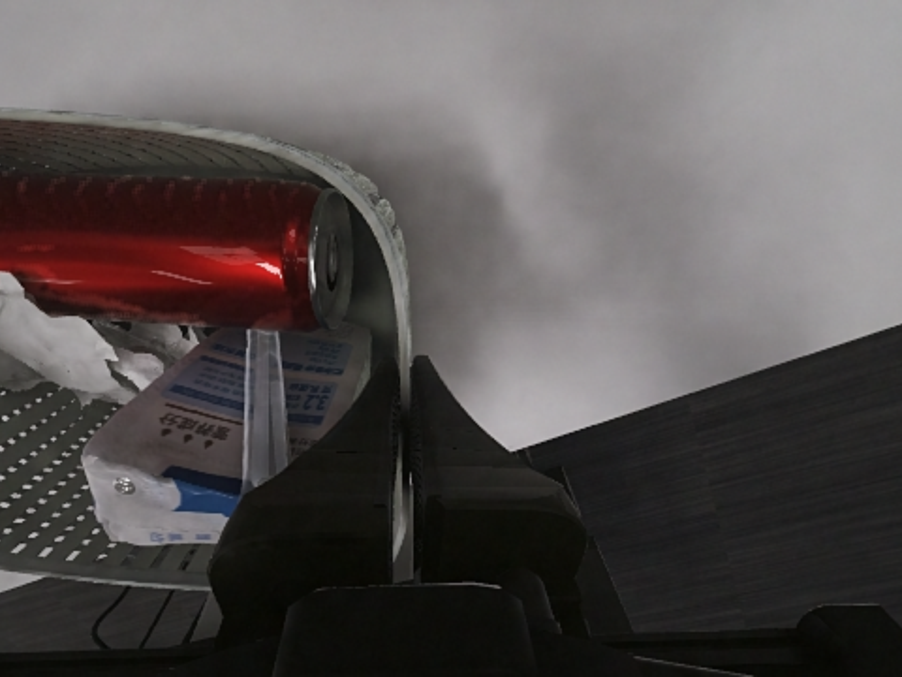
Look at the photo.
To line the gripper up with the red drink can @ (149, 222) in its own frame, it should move 3.3 inches to the left and 1.7 inches up.
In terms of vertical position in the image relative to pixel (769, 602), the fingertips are further up.
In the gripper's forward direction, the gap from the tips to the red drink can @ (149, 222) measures 1.3 inches.
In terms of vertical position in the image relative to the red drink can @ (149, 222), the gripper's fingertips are further down.
